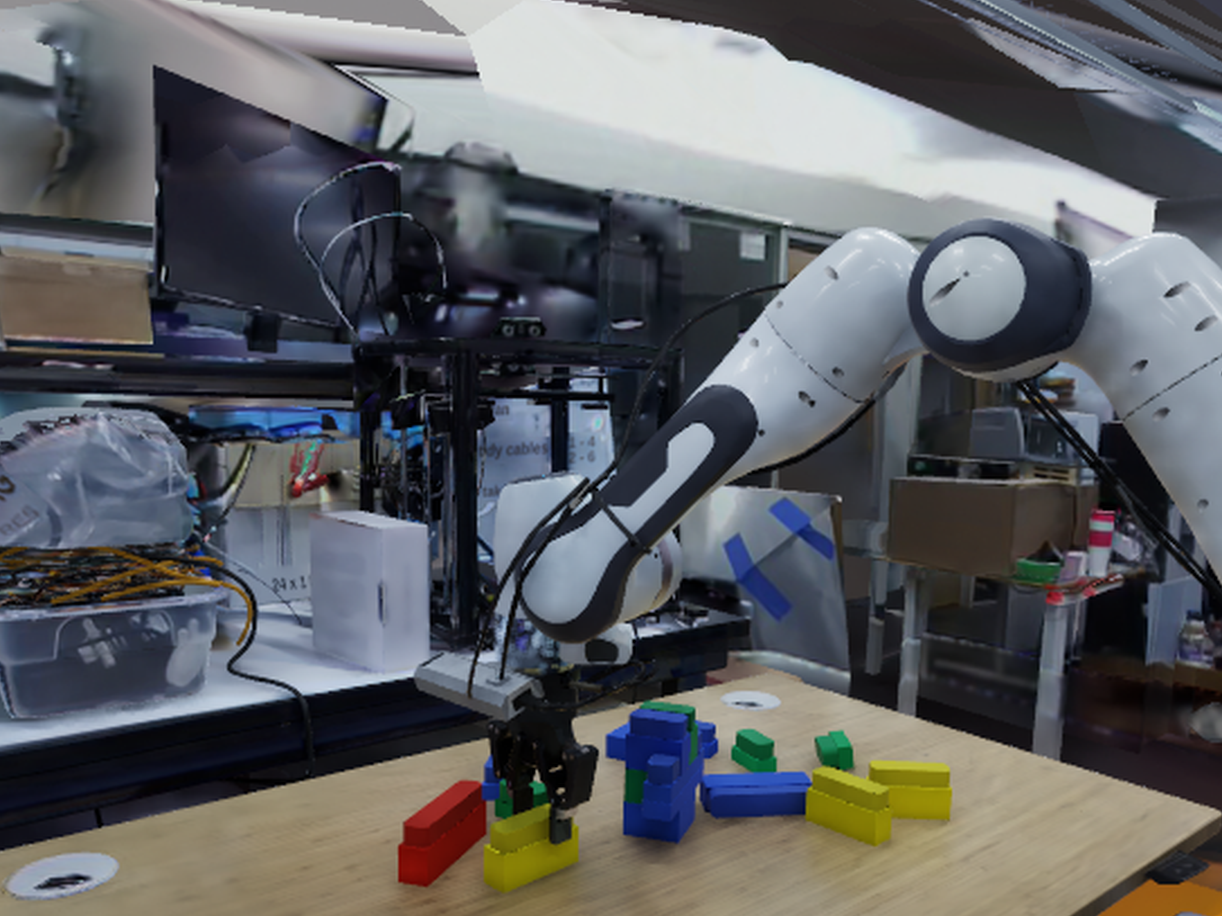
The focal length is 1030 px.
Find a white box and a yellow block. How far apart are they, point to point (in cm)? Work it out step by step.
White box: pixel (392, 622), depth: about 144.4 cm
Yellow block: pixel (532, 849), depth: about 99.2 cm
Gap across the image: about 33.8 cm
Depth gap = 144.4 - 99.2 = 45.2 cm
Distance = sqrt(gap across the image^2 + depth gap^2) = sqrt(33.8^2 + 45.2^2) = 56.4 cm
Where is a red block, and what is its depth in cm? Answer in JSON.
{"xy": [451, 811], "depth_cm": 101.7}
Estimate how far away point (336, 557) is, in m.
1.504
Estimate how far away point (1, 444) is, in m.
1.253
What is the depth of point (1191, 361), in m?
0.672
